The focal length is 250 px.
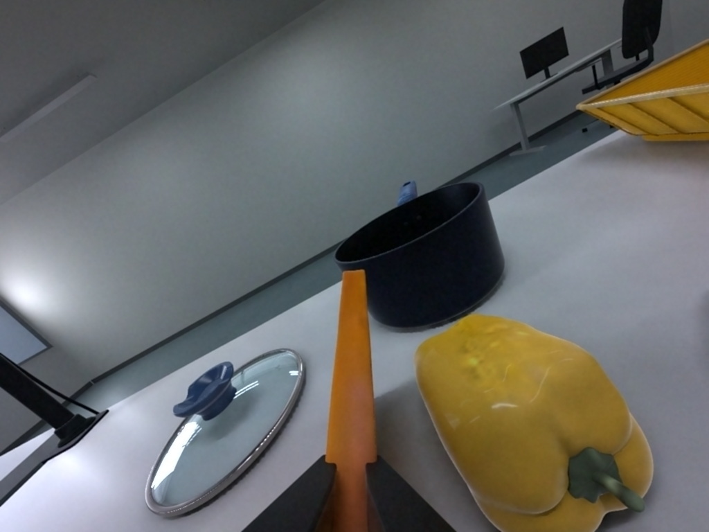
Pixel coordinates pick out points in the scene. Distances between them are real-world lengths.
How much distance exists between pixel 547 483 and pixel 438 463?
2.99 inches

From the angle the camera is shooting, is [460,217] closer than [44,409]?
Yes

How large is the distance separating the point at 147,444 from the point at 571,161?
739 mm

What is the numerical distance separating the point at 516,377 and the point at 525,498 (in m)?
0.04

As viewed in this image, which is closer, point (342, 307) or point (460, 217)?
point (342, 307)

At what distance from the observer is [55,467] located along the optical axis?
388mm

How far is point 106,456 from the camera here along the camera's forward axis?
336mm

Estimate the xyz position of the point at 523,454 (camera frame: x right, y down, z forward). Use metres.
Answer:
(0.053, 0.059, 0.079)

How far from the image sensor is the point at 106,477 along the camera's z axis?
0.958 feet

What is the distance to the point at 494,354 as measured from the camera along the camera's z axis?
0.10 metres

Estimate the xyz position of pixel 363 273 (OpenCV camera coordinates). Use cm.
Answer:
(0.5, 0.4, 13.5)

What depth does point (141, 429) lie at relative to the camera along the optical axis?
35.2 cm

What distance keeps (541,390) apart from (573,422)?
0.01m

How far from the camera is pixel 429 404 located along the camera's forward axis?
11.2 cm

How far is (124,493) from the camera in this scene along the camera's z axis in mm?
250

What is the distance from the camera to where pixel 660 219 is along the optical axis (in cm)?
21.2

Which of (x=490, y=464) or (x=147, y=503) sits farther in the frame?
(x=147, y=503)
